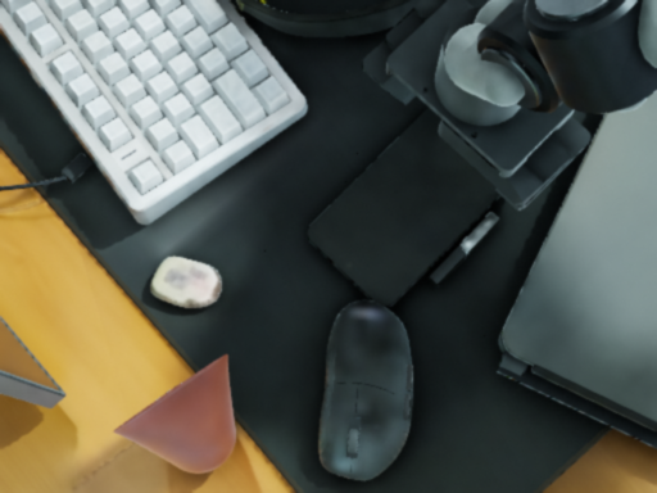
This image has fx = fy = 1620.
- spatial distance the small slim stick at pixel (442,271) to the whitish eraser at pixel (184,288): 168 mm
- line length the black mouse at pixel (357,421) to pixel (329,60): 254 mm
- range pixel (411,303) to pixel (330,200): 88 mm
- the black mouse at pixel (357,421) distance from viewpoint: 1005 mm
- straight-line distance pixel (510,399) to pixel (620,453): 78 mm
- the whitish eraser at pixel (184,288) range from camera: 1052 mm
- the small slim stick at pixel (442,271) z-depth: 1054 mm
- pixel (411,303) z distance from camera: 1060 mm
